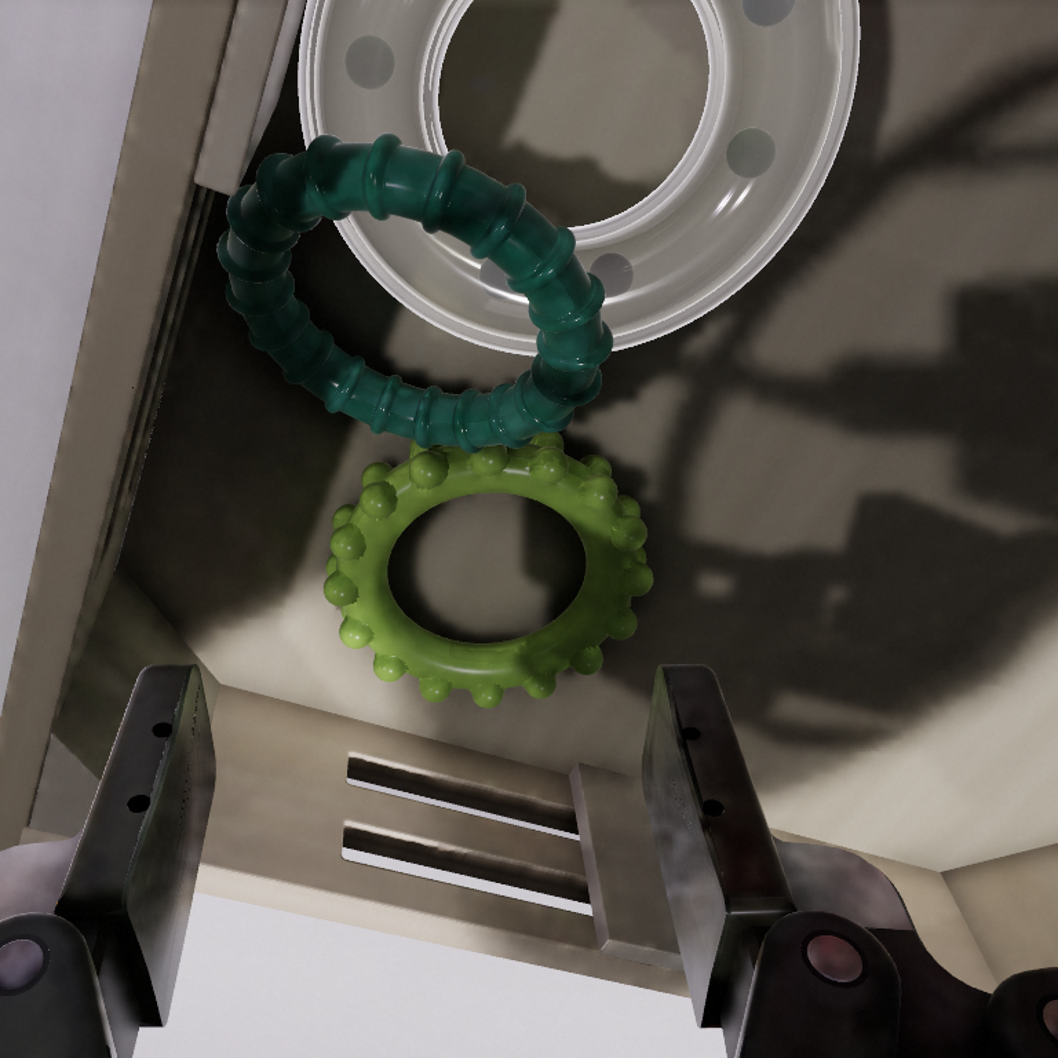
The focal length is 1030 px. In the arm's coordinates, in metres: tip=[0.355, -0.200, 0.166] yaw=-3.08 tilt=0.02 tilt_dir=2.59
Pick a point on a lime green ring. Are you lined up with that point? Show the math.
Lime green ring: pixel (438, 666)
Spot straight below the gripper: (420, 421)
Offset right in the image ≈ 0.004 m
Offset up in the image ≈ -0.053 m
Image right, in the arm's axes = (cos(yaw), sin(yaw)) = (cos(-3.08), sin(-3.08)) = (-0.998, -0.062)
Image up, in the arm's axes = (-sin(yaw), cos(yaw)) = (0.062, -0.998)
Move = offset right * image right + offset up * image up = 0.004 * (-0.998, -0.062) + (-0.053) * (0.062, -0.998) = (-0.007, 0.053) m
Goal = tip + move = (0.355, -0.200) + (-0.007, 0.053) = (0.348, -0.147) m
Length of the move = sqrt((-0.007)^2 + 0.053^2) = 0.053 m
Lined up (within 0.02 m)? 0.053 >= 0.02, so no
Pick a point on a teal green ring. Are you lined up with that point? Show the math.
Teal green ring: pixel (357, 186)
Spot straight below the gripper: (420, 421)
Offset right in the image ≈ -0.009 m
Offset up in the image ≈ 0.056 m
Image right, in the arm's axes = (cos(yaw), sin(yaw)) = (cos(-3.08), sin(-3.08)) = (-0.998, -0.062)
Image up, in the arm's axes = (-sin(yaw), cos(yaw)) = (0.062, -0.998)
Move = offset right * image right + offset up * image up = -0.009 * (-0.998, -0.062) + 0.056 * (0.062, -0.998) = (0.012, -0.055) m
Goal = tip + move = (0.355, -0.200) + (0.012, -0.055) = (0.367, -0.255) m
Length of the move = sqrt(0.012^2 + (-0.055)^2) = 0.056 m
Lined up (within 0.02 m)? 0.056 >= 0.02, so no
